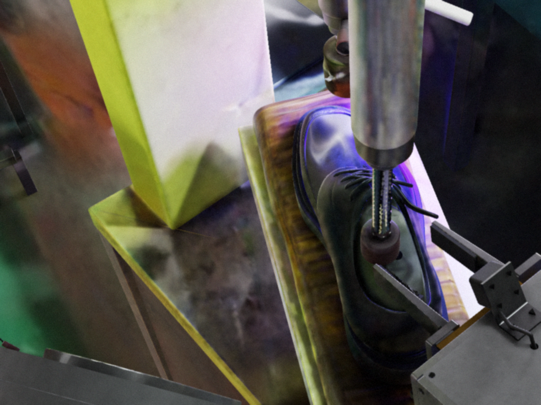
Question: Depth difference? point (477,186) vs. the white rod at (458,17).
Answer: 1.07 metres

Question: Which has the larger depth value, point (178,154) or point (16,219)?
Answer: Point (16,219)

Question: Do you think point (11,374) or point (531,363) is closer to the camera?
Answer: Point (11,374)

